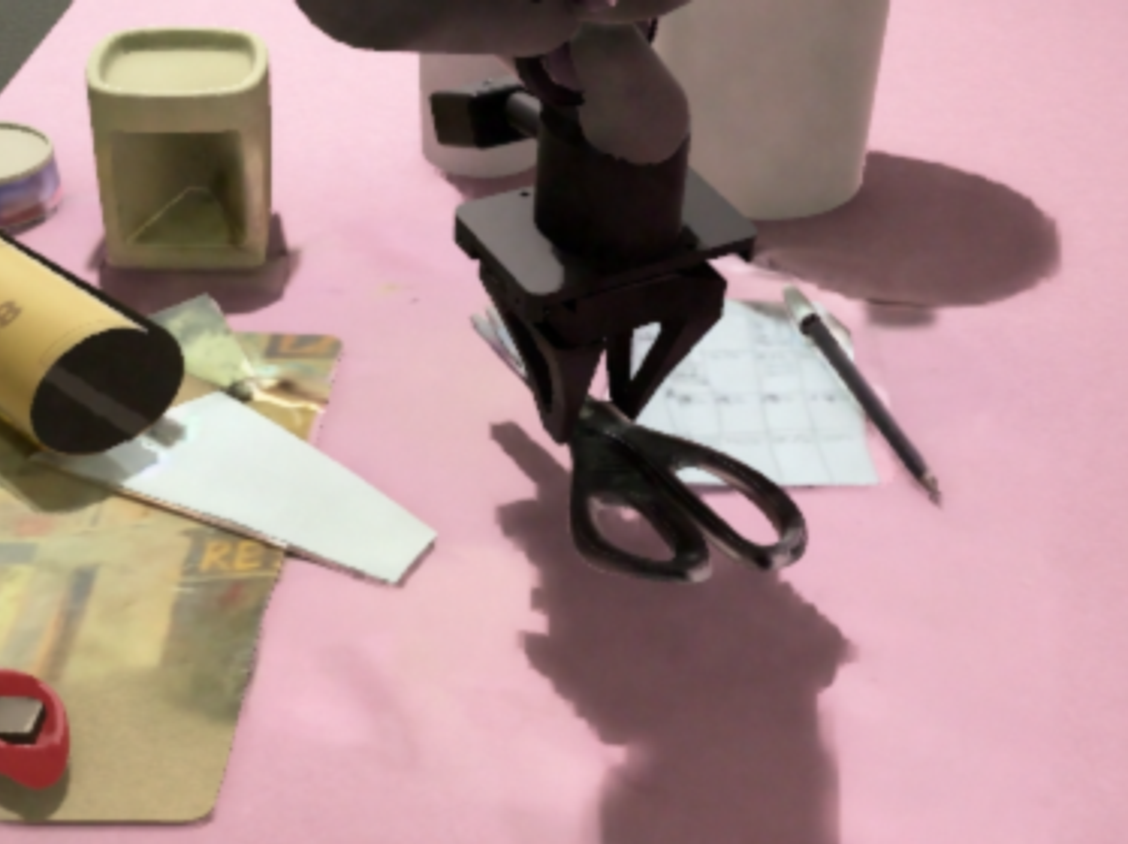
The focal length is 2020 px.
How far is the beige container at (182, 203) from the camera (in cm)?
101.4
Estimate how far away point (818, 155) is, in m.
1.067
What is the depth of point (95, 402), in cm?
89.5
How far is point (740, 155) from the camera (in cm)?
106.0
